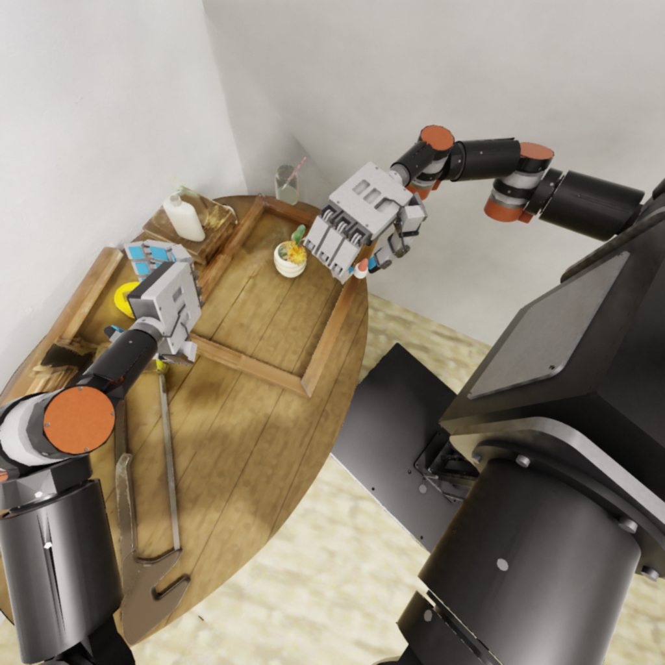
Order the spot at [223, 630] and the hacksaw at [135, 580] by distance to the camera: which is closest?
Answer: the hacksaw at [135, 580]
In this picture, how far from the camera is the spot at [368, 338], in centimeters? No need to be exact.
Answer: ~166 cm
camera to the cream pot at [291, 263] distance pls
Use centimeters. No need to be exact.
Answer: ~78 cm
From where this photo was taken, how far away is the spot at [447, 449], in centimeters? No need to be exact.
Answer: ~108 cm
Is the spot at [226, 654] more than 50 cm from where the picture was taken? Write 1 for yes and 0 for no.
Answer: 1
Which object lies further away from the lens, the spot at [589, 298] or the spot at [168, 332]?
Answer: the spot at [168, 332]
Depth estimate for the spot at [337, 429], please. Use centimeters. No need to be exact.
Answer: ~72 cm
How long would a straight line from the spot at [368, 338] to the hacksaw at [135, 580] be, in centimeters? No need to be exact.
Answer: ~132 cm
